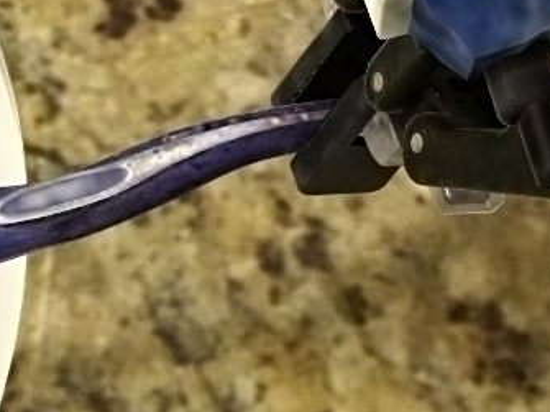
**What is the distance between the camera and point (161, 191), in metres? No need to be exact.**
0.88

**Depth of the purple razor at (81, 201) from the viewer, in metres? No need to be exact.**
0.88

**what is distance of point (138, 22) to the camera
In metres, please. No need to be exact.**
0.97

**Estimate the distance between the camera and point (123, 174). In metres, please. No need to be exact.**
0.88

**How far off is point (453, 109) from whoever took this picture, in metres? No need to be exact.**
0.84

**For the log: distance between the purple razor at (81, 201) and point (68, 84), in metres? No need to be exact.**
0.09

**What distance separates point (186, 189) from the camera, in metres? No need to be exact.**
0.88

**Could you estimate how far point (5, 245) is from the camera, in metres? No need to be exact.**
0.88

